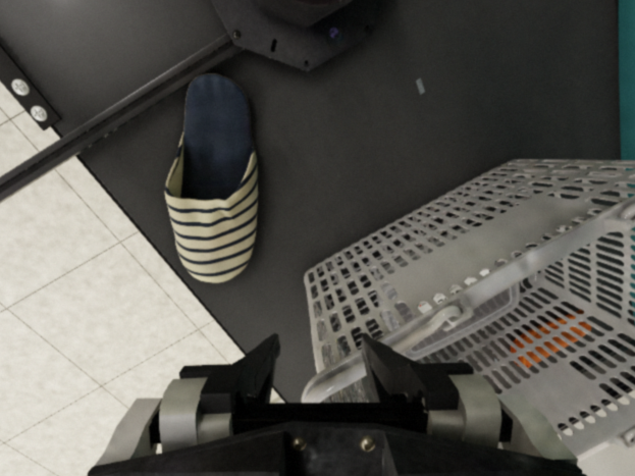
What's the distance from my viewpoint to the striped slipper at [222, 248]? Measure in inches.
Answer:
16.7 inches
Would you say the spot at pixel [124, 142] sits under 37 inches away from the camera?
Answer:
yep
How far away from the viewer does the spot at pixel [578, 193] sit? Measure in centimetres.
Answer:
35.4 centimetres
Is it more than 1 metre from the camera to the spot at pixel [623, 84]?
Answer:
nope
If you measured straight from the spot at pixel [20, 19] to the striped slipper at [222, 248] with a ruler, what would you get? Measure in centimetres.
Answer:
30.4 centimetres
